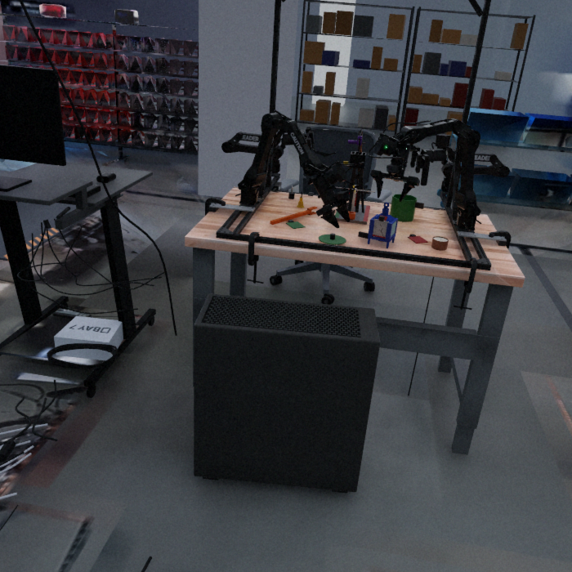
Is point (x=309, y=262) at a shallower depth than point (x=462, y=462)?
Options: No | Yes
No
Say which is more distant from the camera: point (x=140, y=395) or point (x=173, y=337).
Options: point (x=173, y=337) | point (x=140, y=395)
point (x=173, y=337)
How much farther from the camera is point (x=469, y=301) than point (x=231, y=207)?
Options: 1.35 meters | 0.69 meters
1.35 meters
What distance separates the lantern @ (x=386, y=211) from the camera?
Options: 2.04 meters | 1.22 meters | 3.40 meters
2.04 meters
